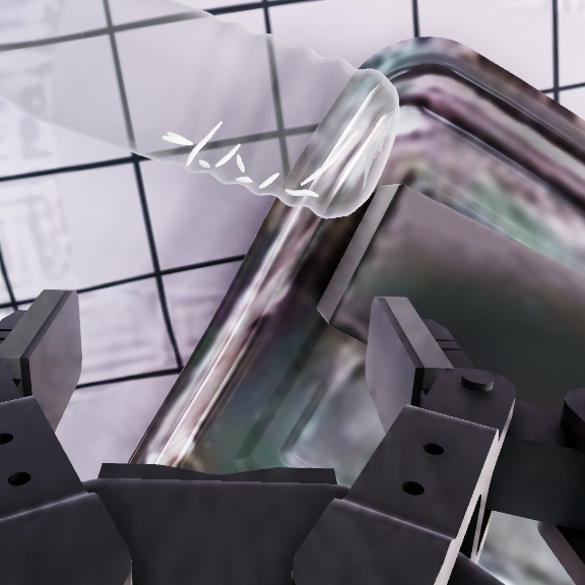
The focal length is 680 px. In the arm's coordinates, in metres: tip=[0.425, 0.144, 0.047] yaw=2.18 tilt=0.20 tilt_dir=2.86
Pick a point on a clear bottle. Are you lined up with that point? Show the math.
Clear bottle: at (169, 82)
Going straight down, the gripper lands at: (192, 267)
Gap right in the image ≈ -0.010 m
Gap up in the image ≈ 0.056 m
Image right, in the arm's axes = (cos(yaw), sin(yaw)) = (cos(2.18), sin(2.18)) = (-0.572, 0.820)
Image up, in the arm's axes = (-sin(yaw), cos(yaw)) = (-0.820, -0.572)
Move = gap right × image right + gap up × image up = -0.010 × (-0.572, 0.820) + 0.056 × (-0.820, -0.572) = (-0.040, -0.040) m
New position = tip + move = (0.425, 0.144) + (-0.040, -0.040) = (0.385, 0.104) m
Distance to move = √((-0.040)² + (-0.040)²) = 0.057 m
Lined up (within 0.02 m)? 0.057 ≥ 0.02, so no
